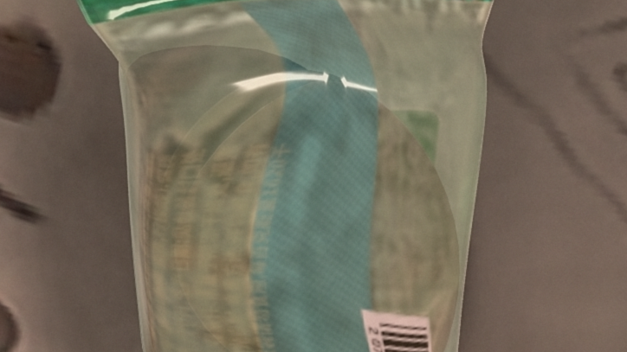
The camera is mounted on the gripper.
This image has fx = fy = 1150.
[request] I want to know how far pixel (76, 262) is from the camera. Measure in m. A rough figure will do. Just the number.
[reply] 0.17
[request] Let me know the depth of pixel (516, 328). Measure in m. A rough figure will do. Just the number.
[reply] 0.19
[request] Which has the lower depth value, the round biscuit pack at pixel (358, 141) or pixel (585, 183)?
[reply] round biscuit pack at pixel (358, 141)
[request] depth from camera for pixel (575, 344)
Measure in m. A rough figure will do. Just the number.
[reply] 0.19
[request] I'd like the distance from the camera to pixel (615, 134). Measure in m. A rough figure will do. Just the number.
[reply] 0.18
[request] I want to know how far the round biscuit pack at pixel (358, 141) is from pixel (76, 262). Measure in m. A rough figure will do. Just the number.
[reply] 0.05
